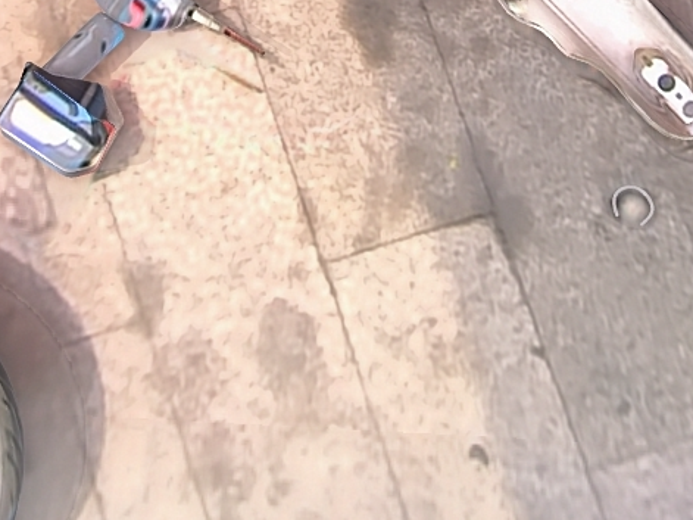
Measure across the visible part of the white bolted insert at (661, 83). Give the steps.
Real size ≈ 10.3 cm
Endpoints: (636, 48), (691, 123)
Apparent size = √((691 - 636)² + (123 - 48)²) = 93 px
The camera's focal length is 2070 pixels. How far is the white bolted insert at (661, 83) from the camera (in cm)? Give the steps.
Distance from the camera = focal length · real size / apparent size = 2070 · 10.3 / 93 = 229.3 cm
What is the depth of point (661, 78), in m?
2.341
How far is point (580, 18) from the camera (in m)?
2.358
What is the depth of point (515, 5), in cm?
235.2
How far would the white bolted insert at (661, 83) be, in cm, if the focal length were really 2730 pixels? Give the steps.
Distance from the camera = focal length · real size / apparent size = 2730 · 10.3 / 93 = 302.4 cm
